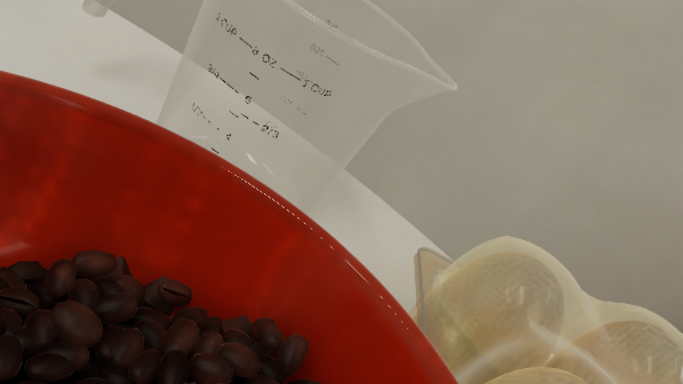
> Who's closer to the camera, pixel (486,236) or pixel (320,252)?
pixel (320,252)
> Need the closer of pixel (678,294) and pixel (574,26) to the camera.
pixel (574,26)
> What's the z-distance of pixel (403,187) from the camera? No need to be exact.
about 0.60 metres
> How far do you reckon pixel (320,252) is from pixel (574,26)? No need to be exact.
about 0.46 metres
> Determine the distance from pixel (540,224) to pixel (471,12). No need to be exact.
about 0.23 metres
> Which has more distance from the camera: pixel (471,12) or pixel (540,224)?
pixel (540,224)
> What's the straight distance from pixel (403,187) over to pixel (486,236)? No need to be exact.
about 0.11 metres
